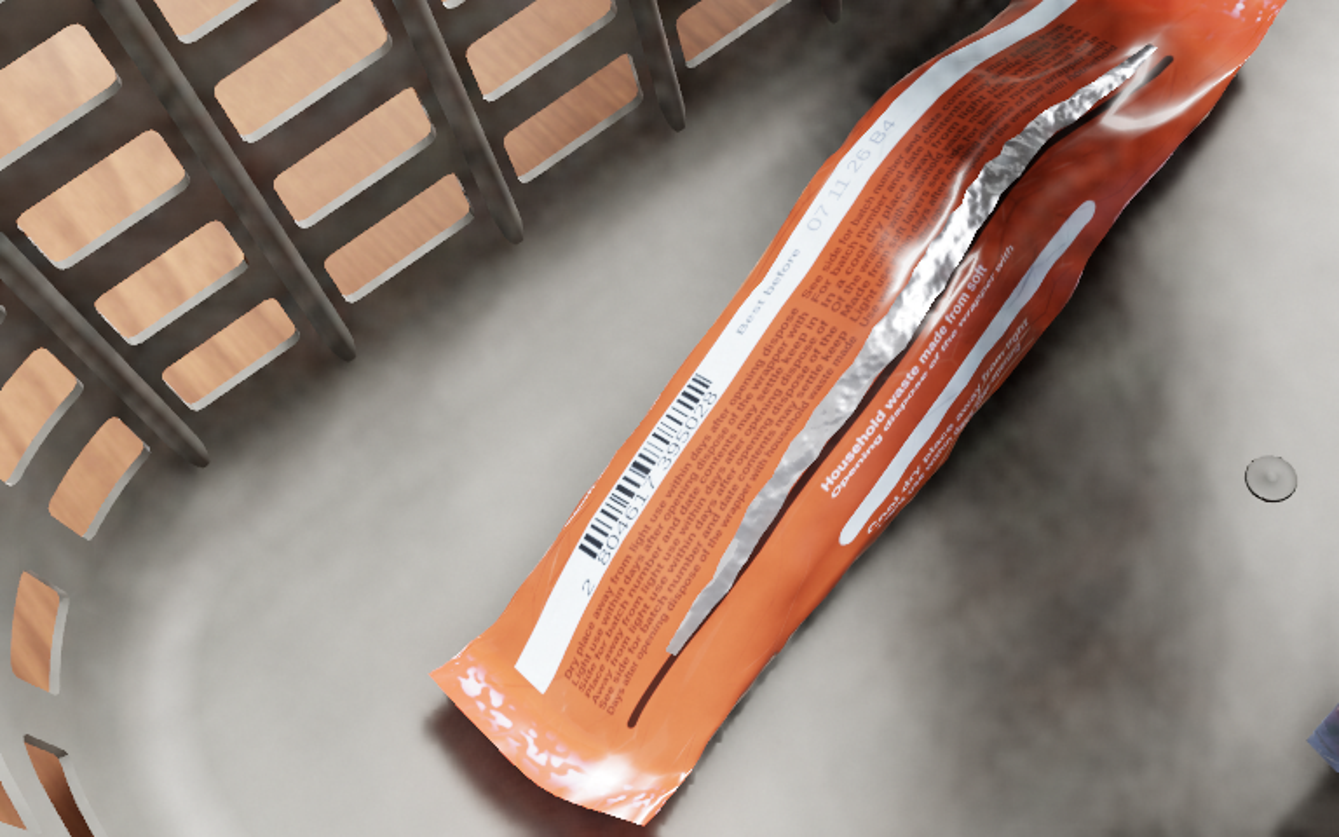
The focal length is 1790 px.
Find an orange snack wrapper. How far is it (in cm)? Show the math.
Pixel: (661, 600)
Edges: (753, 270), (960, 430)
Size in pixels = √((960 - 753)² + (430 - 270)²) = 262 px
Physical size ≈ 4.4 cm
Depth = focal length · physical size / size in pixels = 1790 · 4.4 / 262 = 30.1 cm
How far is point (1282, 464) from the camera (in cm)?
29.6
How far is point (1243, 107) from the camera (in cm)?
32.6
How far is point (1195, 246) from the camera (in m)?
0.315
